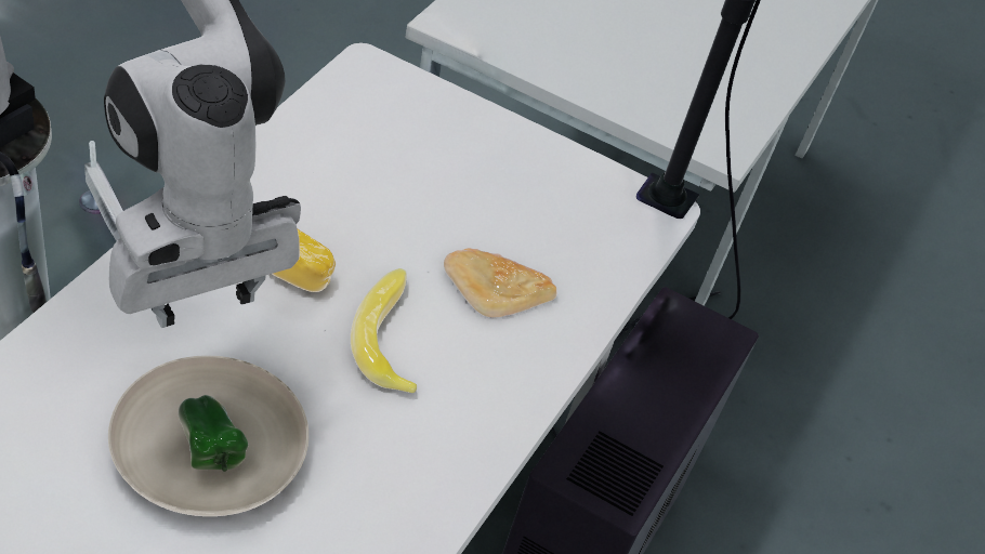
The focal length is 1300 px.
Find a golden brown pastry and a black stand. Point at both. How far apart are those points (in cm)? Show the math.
Golden brown pastry: at (527, 288), depth ≈ 167.9 cm
Black stand: at (681, 197), depth ≈ 184.7 cm
Difference across the image ≈ 27.7 cm
Depth difference = 184.7 − 167.9 = 16.8 cm
Straight-line distance = √(difference across the image² + depth difference²) = √(27.7² + 16.8²) = 32.4 cm
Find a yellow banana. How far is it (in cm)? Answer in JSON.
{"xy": [376, 314], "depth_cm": 161.4}
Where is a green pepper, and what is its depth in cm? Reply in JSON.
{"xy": [201, 435], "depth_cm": 141.9}
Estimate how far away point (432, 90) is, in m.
1.968
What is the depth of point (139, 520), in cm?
142.3
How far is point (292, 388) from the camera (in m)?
1.565
